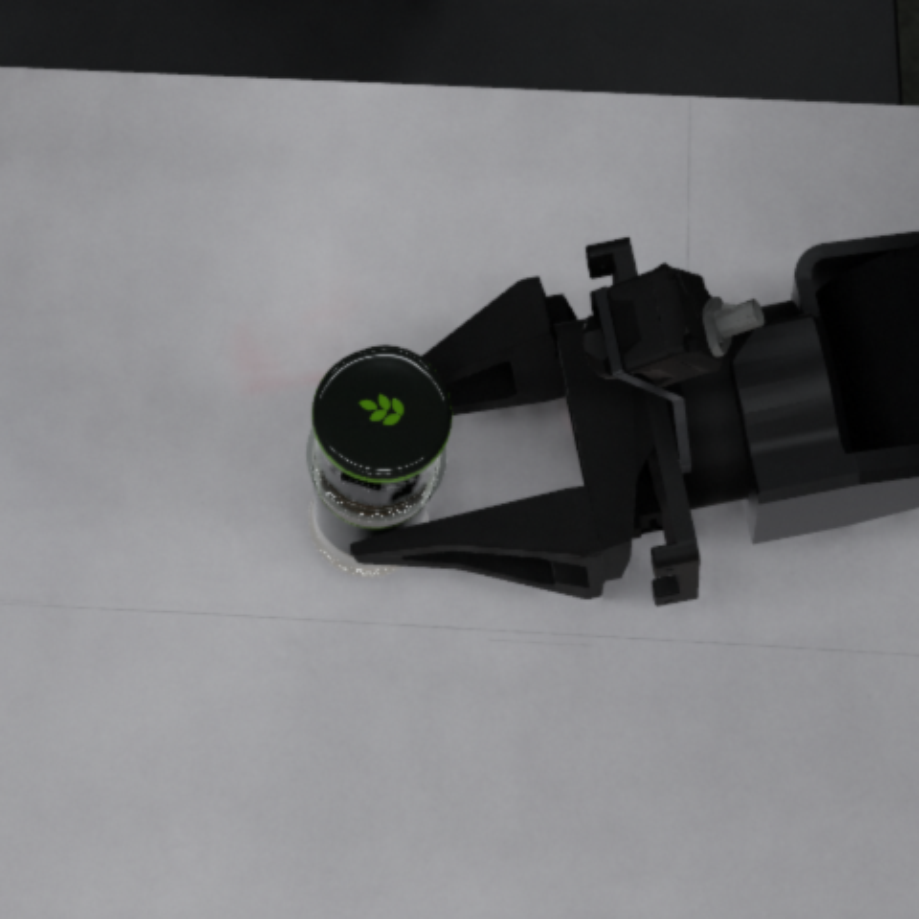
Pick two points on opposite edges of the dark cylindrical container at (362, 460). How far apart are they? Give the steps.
True size ≈ 4.2 cm
Endpoints: (306, 454), (445, 469)
Apparent size = sqrt((445 - 306)^2 + (469 - 454)^2) = 140 px
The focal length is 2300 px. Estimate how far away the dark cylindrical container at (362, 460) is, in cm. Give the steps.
Distance = focal length * true size / apparent size = 2300 * 4.2 / 140 = 69.0 cm
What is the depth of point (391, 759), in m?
0.758
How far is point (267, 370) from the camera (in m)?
0.798
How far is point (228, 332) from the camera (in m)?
0.803
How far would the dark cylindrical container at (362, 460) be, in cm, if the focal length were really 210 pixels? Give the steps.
Distance = focal length * true size / apparent size = 210 * 4.2 / 140 = 6.3 cm
